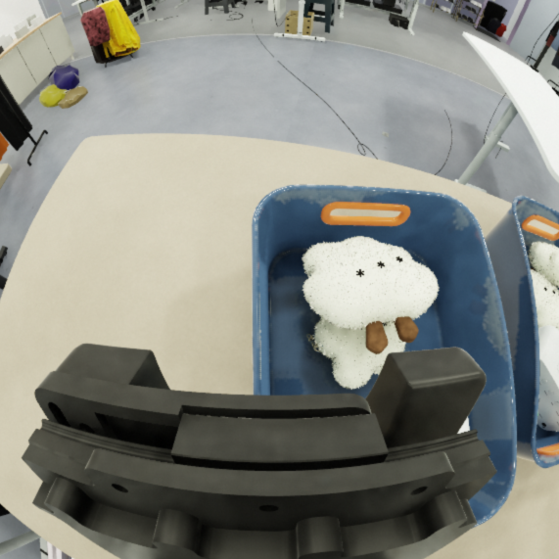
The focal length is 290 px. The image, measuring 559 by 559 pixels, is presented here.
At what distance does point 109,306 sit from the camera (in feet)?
0.896

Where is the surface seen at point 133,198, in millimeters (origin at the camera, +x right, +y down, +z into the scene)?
(-189, -105, 326)

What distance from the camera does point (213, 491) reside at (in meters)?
0.025

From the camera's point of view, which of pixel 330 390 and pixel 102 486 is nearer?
pixel 102 486

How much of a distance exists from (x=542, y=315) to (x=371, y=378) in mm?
229

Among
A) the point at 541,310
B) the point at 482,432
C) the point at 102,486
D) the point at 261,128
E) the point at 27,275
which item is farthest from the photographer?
the point at 261,128

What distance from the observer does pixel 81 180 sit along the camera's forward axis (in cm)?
34.1

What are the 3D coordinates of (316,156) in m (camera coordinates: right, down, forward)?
(0.049, -0.164, 0.353)

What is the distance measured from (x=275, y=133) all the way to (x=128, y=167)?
1479 millimetres

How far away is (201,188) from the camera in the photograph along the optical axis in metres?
0.330

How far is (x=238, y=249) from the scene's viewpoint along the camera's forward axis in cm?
30.0

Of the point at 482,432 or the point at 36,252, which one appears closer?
the point at 482,432

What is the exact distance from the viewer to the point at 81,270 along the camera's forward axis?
0.288 metres

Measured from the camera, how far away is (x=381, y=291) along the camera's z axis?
0.609 feet

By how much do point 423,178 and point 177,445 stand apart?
16.29 inches

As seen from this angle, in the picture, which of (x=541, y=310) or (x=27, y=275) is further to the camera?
(x=27, y=275)

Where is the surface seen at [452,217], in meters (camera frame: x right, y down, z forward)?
(0.163, -0.058, 0.230)

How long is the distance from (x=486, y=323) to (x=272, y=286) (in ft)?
0.667

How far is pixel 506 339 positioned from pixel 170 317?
305 mm

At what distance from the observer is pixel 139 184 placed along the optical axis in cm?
33.4

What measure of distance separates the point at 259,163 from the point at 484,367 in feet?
1.110

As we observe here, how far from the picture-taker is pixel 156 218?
0.314m

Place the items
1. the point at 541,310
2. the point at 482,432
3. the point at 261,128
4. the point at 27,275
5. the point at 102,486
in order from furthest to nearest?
the point at 261,128 > the point at 27,275 > the point at 541,310 > the point at 482,432 > the point at 102,486
